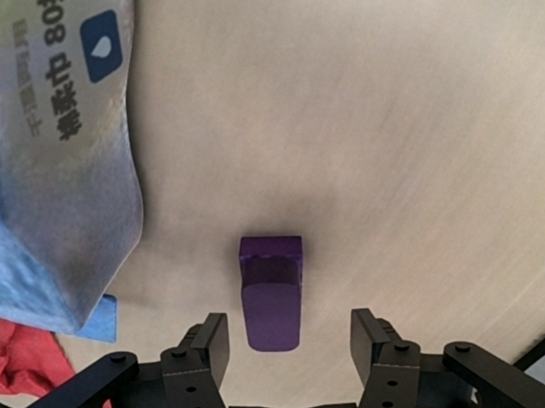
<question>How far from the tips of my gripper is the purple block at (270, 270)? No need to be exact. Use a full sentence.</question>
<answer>The purple block at (270, 270) sits 4 cm from the gripper's fingertips.</answer>
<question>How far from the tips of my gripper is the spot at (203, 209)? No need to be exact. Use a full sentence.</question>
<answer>The spot at (203, 209) sits 8 cm from the gripper's fingertips.</answer>
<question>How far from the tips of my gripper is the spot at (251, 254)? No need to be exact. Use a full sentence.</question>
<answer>The spot at (251, 254) sits 5 cm from the gripper's fingertips.</answer>
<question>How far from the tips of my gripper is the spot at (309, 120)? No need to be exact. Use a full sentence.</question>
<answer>The spot at (309, 120) sits 9 cm from the gripper's fingertips.</answer>
